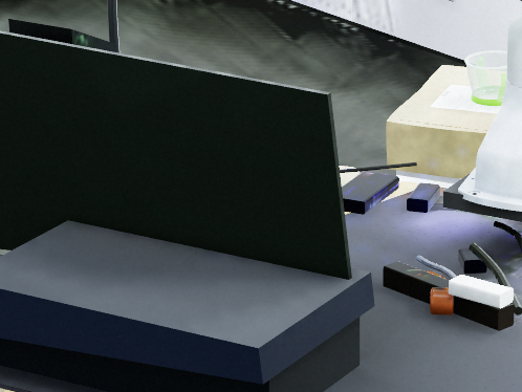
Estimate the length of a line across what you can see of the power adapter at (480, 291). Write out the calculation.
Physical size ~ 8.7 cm
Endpoints: (448, 282), (512, 300)
Apparent size = sqrt((512 - 448)**2 + (300 - 282)**2) = 66 px
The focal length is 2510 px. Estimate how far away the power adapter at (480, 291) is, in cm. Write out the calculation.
Depth = focal length * physical size / apparent size = 2510 * 8.7 / 66 = 330.9 cm
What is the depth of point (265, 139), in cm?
307.7
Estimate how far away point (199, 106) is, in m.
3.11
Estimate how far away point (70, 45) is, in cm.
318.2
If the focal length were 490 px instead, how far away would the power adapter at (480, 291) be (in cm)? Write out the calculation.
Depth = focal length * physical size / apparent size = 490 * 8.7 / 66 = 64.6 cm
